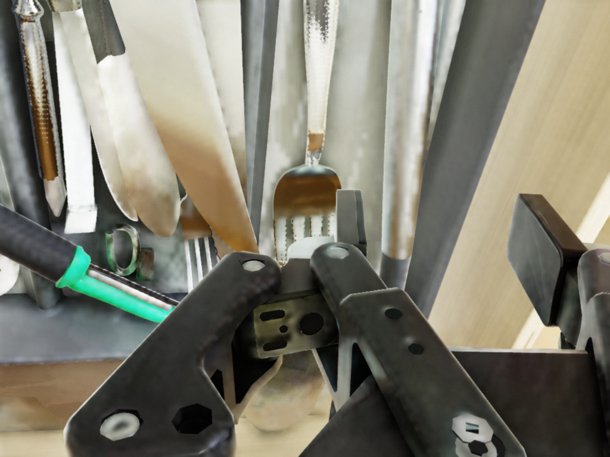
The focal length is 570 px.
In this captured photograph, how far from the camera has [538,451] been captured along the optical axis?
0.260 ft

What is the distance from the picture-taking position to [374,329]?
0.094 metres

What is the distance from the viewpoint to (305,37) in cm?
25.5

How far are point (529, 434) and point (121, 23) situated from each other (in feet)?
0.706

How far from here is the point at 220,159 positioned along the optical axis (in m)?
0.257

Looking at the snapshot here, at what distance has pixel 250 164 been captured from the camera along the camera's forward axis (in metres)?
0.290

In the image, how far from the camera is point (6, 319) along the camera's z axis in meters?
0.322

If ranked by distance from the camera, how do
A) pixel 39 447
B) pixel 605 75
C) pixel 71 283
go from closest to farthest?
pixel 605 75 < pixel 71 283 < pixel 39 447

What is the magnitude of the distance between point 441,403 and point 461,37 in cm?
22.8

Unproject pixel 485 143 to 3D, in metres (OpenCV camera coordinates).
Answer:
(0.085, -0.040, 0.267)

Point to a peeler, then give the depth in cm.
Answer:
[59,253], 28.5 cm

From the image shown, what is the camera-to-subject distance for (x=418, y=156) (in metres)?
0.266

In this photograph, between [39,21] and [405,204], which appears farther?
[405,204]

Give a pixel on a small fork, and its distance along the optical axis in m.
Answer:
[194, 218], 0.311 m

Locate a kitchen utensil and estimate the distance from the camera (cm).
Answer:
(405, 138), 26.1 cm

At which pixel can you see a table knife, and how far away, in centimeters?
(75,43), 23.9 centimeters

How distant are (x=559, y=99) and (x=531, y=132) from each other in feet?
0.079

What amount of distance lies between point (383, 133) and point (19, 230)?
19.0cm

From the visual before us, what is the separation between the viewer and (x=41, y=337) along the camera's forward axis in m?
0.319

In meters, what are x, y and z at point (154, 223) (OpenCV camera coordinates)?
(-0.079, -0.003, 0.300)

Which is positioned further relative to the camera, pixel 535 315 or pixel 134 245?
pixel 134 245
